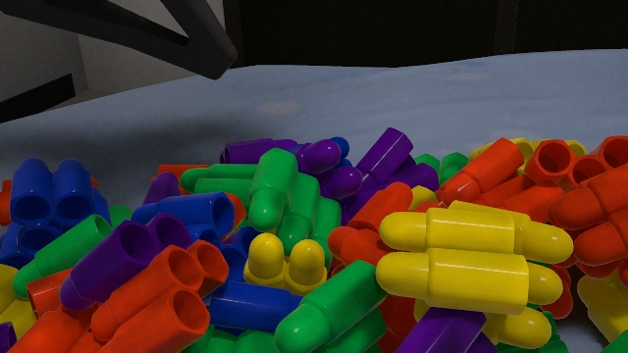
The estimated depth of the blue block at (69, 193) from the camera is 23.0 cm.
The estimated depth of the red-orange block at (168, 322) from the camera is 16.8 cm.
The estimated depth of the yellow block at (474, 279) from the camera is 16.4 cm.
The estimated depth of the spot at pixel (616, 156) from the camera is 26.5 cm.
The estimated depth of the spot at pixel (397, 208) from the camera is 23.4 cm.
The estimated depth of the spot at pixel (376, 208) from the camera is 22.9 cm.
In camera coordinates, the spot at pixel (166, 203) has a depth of 22.2 cm.
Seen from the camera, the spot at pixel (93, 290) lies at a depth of 18.7 cm.
